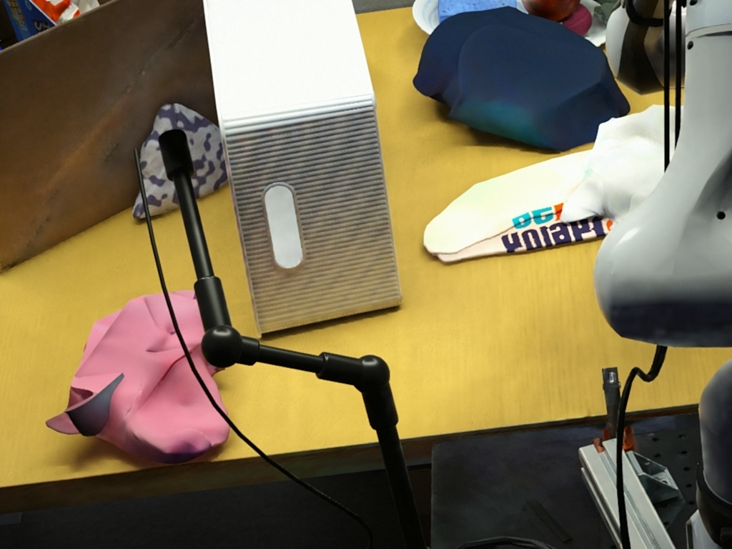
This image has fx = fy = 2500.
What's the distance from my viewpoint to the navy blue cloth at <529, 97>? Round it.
10 feet
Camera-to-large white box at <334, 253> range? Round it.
9 feet
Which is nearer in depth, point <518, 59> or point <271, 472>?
point <271, 472>
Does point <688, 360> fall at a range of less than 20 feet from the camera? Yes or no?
yes
